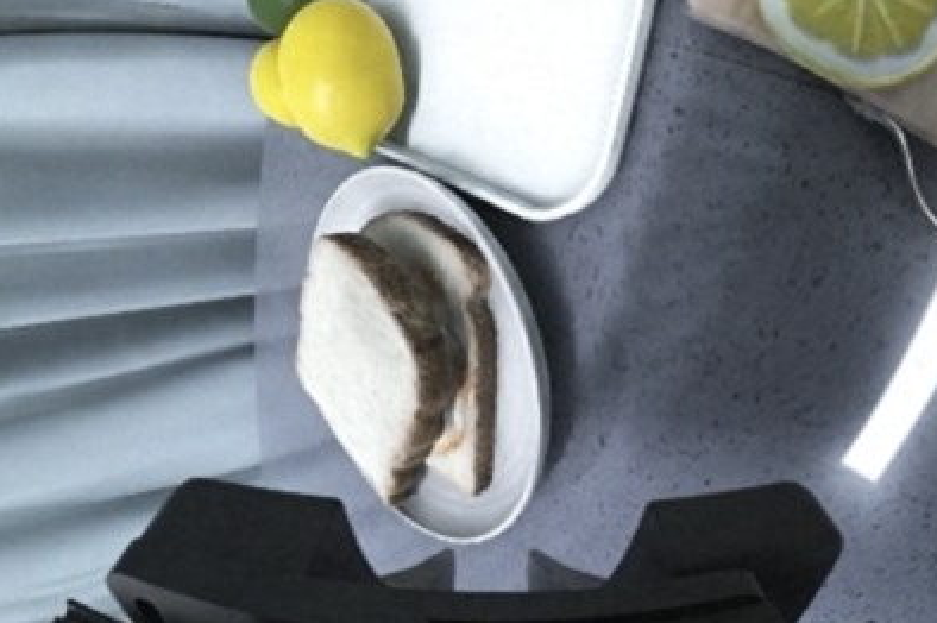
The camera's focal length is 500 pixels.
To get my fingers lined up with the white plate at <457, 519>, which way and how far do I move sideways? (Unit: millimetres) left: 18 mm
In this picture, the bread slice at <376, 367> is left of the gripper or right? left
Forward gap along the approach axis between gripper tips and the bread slice at <376, 367>? (Unit: millimetres) 85 mm
How far ahead along the tool axis is the white plate from the TCP? (Unit: millimetres) 85 mm
Are my fingertips within 100 mm of the yellow lemon at <343, 70>? (yes/no) no
